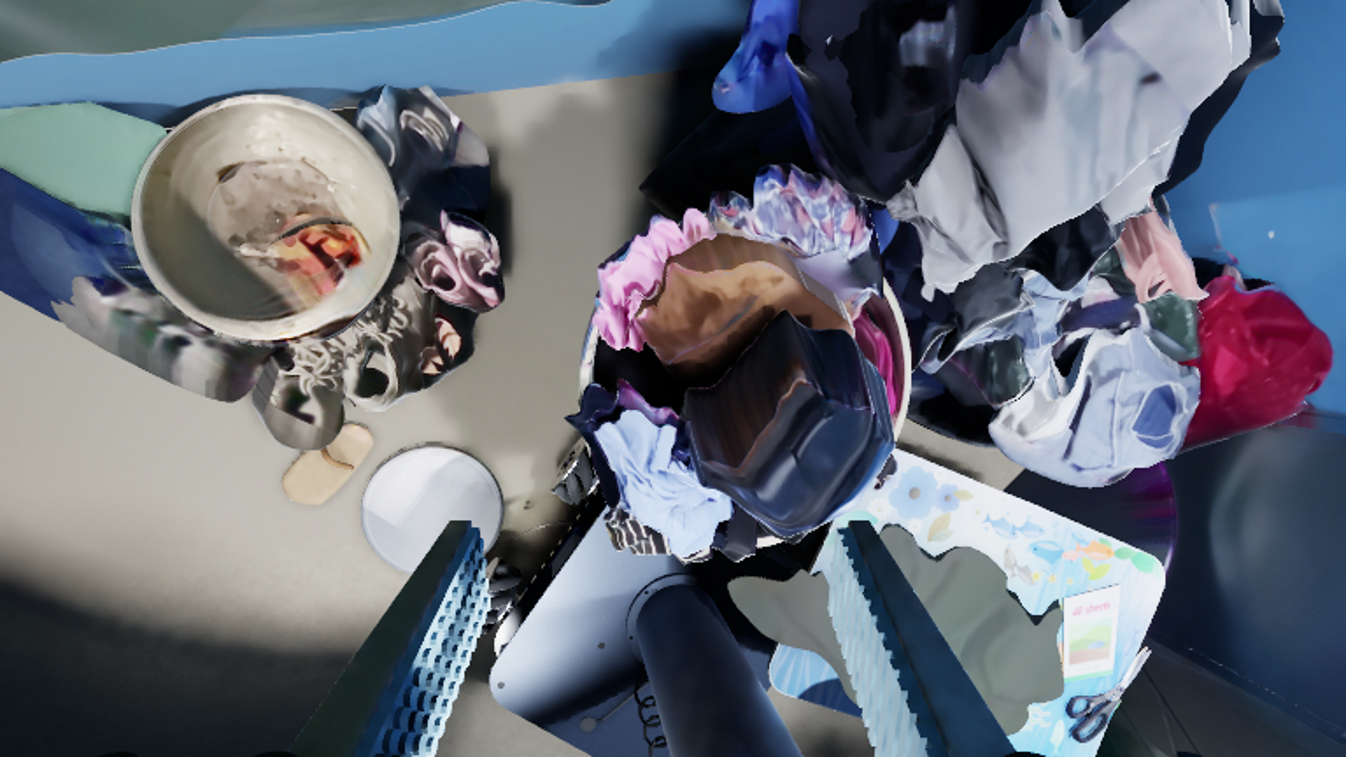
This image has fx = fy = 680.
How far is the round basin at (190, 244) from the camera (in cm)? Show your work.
Physical size ~ 42.2 cm
Edges: (265, 93), (265, 346)
Size in the image = 346 - 93 = 253 px
Distance from the camera = focal length * physical size / size in the image = 680 * 42.2 / 253 = 113.4 cm
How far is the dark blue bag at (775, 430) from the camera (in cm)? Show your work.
Physical size ~ 24.1 cm
Edges: (690, 459), (886, 393)
Size in the image = sqrt((886 - 690)**2 + (459 - 393)**2) = 207 px
Distance from the camera = focal length * physical size / size in the image = 680 * 24.1 / 207 = 79.2 cm
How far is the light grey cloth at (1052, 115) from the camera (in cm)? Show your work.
Physical size ~ 19.4 cm
Edges: (994, 45), (1113, 189)
Size in the image = sqrt((1113 - 994)**2 + (189 - 45)**2) = 187 px
Distance from the camera = focal length * physical size / size in the image = 680 * 19.4 / 187 = 70.5 cm
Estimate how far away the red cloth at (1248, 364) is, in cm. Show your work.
Physical size ~ 30.9 cm
Edges: (1228, 437), (1271, 282)
Size in the image = sqrt((1271 - 1228)**2 + (437 - 282)**2) = 161 px
Distance from the camera = focal length * physical size / size in the image = 680 * 30.9 / 161 = 130.5 cm
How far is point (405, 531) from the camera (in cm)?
138.4
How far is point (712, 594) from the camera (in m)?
1.256
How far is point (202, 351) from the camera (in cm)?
126.0
